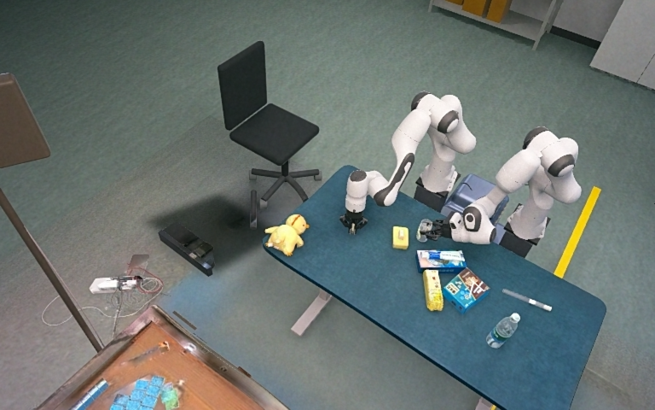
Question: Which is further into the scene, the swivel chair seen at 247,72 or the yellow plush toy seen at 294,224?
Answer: swivel chair

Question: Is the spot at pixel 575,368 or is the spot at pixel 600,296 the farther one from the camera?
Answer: spot at pixel 600,296

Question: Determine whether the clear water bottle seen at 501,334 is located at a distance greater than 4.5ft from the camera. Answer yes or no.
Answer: Yes

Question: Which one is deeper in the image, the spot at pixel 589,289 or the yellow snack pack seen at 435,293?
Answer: spot at pixel 589,289

